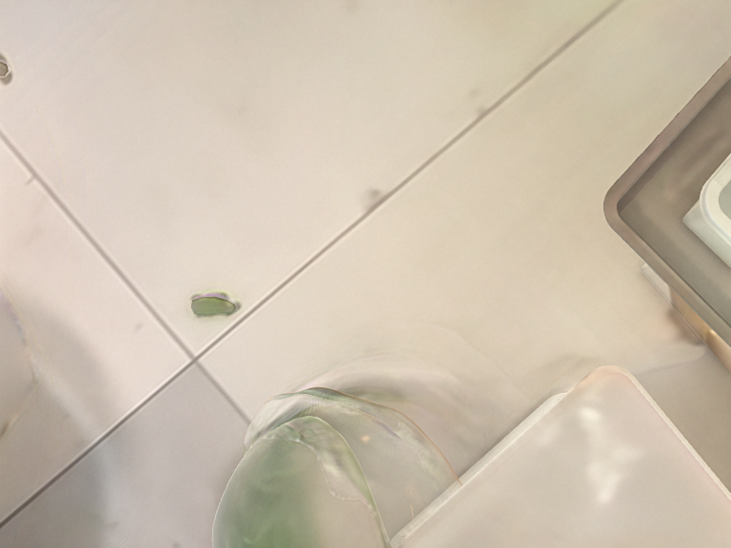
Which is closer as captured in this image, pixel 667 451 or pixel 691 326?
pixel 667 451

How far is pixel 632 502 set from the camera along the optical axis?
1684mm

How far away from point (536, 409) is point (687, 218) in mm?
269

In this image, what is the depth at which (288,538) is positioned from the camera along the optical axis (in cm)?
164.3

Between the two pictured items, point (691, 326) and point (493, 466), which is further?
point (691, 326)

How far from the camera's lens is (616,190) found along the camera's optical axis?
1697 mm

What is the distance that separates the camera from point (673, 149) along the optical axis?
176.1 cm

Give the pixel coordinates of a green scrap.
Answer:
(207, 306)

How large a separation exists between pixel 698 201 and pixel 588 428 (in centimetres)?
26.0

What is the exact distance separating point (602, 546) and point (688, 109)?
1.455 ft

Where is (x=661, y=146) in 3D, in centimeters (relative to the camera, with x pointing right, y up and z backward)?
(29.5, 12.7, -171.2)

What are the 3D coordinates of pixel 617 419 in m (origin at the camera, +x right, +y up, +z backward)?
(0.248, -0.143, -1.690)

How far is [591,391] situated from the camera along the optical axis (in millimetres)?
1689

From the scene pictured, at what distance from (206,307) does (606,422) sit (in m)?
0.425

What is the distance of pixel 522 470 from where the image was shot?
65.60 inches

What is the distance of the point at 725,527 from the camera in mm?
1699

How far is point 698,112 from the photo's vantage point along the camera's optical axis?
1763 millimetres
